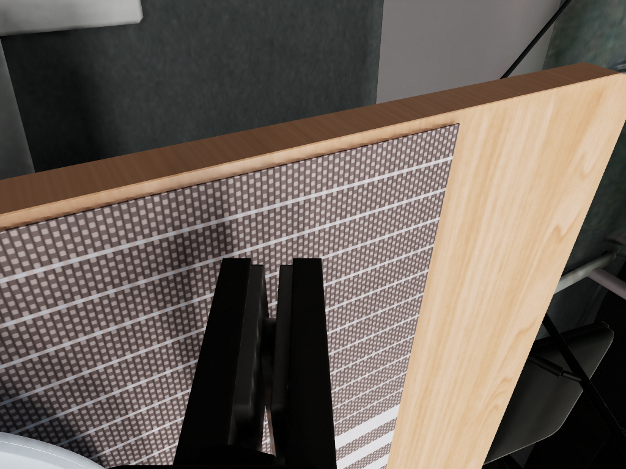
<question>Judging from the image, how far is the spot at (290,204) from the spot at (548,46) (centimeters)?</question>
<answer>122.8</answer>
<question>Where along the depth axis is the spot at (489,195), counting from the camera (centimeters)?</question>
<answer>20.1</answer>
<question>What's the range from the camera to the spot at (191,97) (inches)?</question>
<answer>30.9</answer>
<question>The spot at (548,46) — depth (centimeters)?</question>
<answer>115.4</answer>
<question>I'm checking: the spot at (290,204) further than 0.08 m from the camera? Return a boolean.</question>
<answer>true</answer>
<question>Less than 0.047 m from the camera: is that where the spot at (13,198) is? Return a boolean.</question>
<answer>false</answer>
